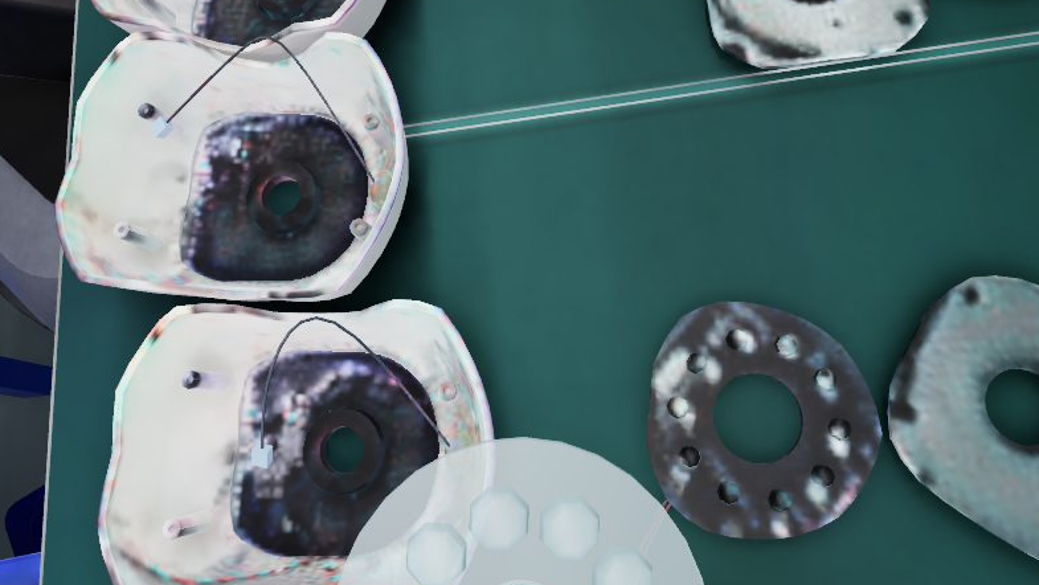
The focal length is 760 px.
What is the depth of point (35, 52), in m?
0.586
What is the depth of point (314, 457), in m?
0.195
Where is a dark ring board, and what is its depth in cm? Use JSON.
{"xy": [789, 481], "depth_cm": 18.4}
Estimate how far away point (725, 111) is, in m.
0.214
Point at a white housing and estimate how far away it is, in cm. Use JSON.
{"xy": [212, 518], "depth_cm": 18.6}
